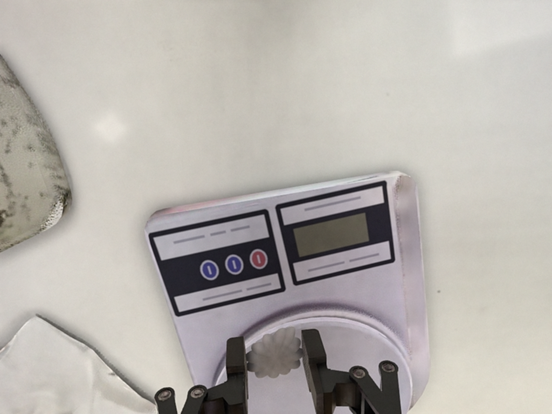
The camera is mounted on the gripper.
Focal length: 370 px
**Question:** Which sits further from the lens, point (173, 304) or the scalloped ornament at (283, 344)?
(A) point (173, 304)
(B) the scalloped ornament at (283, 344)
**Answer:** (A)

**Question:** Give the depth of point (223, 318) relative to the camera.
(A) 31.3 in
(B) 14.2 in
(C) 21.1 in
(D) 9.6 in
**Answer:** (D)

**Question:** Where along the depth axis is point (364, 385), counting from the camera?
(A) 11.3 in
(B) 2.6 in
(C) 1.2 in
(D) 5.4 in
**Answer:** (D)

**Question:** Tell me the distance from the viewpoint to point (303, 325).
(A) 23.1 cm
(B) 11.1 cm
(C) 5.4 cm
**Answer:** (A)

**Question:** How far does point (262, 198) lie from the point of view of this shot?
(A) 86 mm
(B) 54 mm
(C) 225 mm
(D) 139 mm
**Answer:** (C)

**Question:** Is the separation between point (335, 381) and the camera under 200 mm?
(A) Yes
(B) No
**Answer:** (A)

